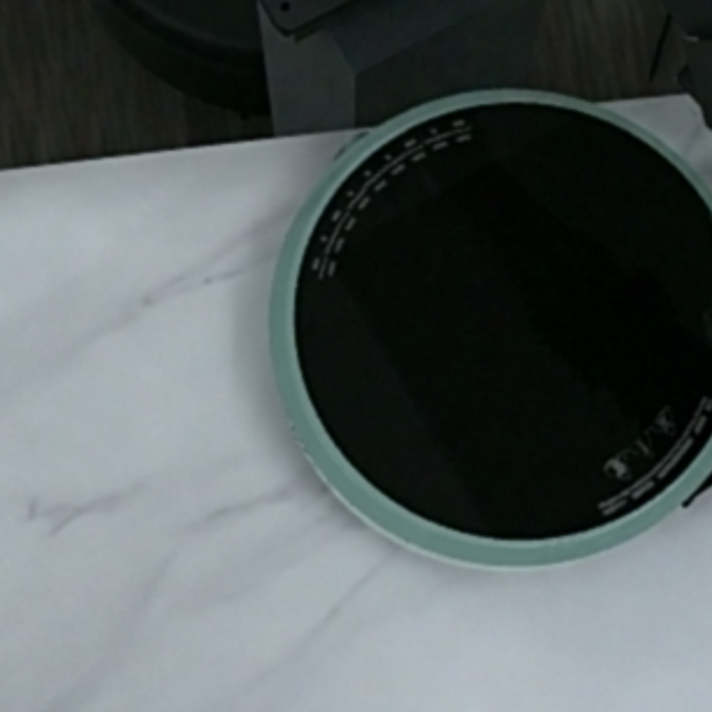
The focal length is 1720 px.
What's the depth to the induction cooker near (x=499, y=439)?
921 mm
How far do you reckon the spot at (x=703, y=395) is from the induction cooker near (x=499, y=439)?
114 mm
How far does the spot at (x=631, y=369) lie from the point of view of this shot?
929 mm
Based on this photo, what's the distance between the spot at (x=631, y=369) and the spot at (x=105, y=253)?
315 mm
